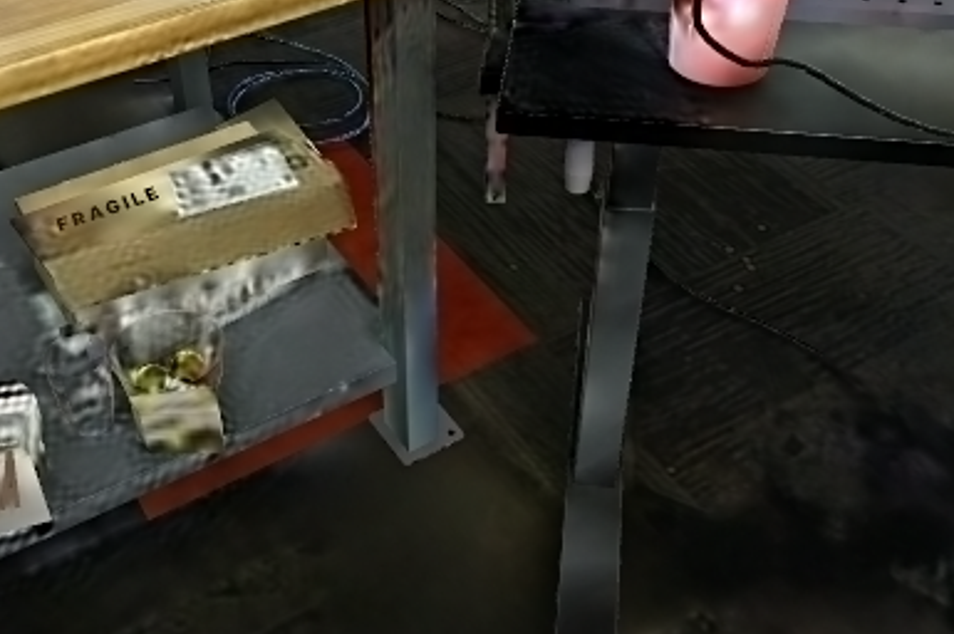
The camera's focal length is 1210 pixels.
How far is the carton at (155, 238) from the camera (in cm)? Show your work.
Actual size ≈ 40.5 cm
Edges: (44, 282), (339, 168)
Size in pixels = √((339 - 44)² + (282 - 168)²) = 316 px
Distance = focal length · actual size / size in pixels = 1210 · 40.5 / 316 = 155.1 cm
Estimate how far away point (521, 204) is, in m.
2.00
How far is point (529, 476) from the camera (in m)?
1.56
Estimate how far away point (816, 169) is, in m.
2.05
